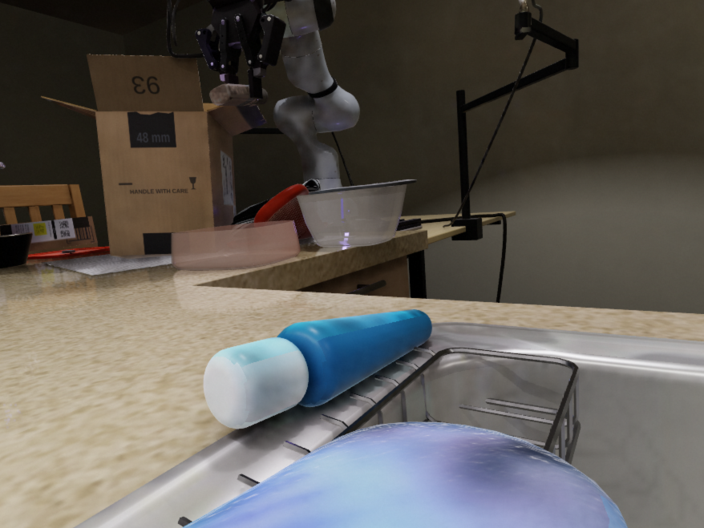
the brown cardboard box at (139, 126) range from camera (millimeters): 759
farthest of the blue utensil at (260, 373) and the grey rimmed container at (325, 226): grey rimmed container
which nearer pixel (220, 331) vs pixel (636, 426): pixel (636, 426)
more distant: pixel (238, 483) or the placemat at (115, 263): placemat at (115, 263)
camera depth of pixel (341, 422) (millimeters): 151
